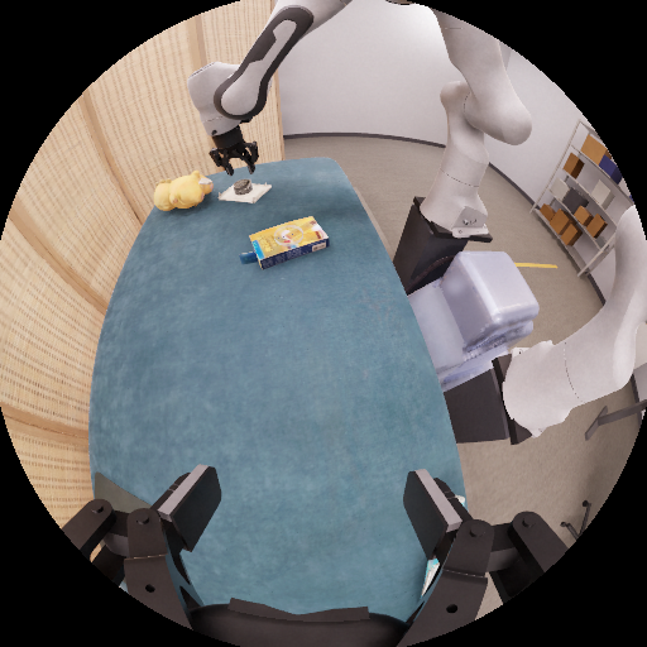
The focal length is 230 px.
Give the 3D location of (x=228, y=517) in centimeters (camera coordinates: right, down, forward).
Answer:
(-14.1, 28.6, 23.3)

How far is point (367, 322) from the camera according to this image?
0.389m

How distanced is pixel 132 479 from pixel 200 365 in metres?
0.265

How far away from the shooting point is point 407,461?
0.922ft

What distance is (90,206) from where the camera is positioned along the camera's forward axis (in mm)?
467

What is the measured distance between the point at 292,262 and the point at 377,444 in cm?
36.6

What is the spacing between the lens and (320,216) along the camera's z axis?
0.529 meters

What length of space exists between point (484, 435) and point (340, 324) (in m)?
0.377

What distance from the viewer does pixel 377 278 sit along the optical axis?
436 mm

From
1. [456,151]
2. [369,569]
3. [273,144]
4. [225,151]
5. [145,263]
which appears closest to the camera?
[369,569]

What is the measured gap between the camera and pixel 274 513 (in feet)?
0.797

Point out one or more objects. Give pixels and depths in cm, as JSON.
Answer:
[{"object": "yellow plush toy", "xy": [185, 188], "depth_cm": 48.7}, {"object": "white flat rectangular slab", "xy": [255, 196], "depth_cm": 57.3}, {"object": "yellow snack box", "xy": [262, 241], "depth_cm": 43.9}]

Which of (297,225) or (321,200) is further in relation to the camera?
(321,200)

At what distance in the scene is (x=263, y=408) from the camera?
1.045ft

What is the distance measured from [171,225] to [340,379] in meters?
0.639

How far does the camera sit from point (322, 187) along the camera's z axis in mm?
603

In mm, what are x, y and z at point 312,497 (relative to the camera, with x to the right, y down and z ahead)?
(-15, 243, 258)

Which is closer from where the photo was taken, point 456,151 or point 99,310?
point 456,151
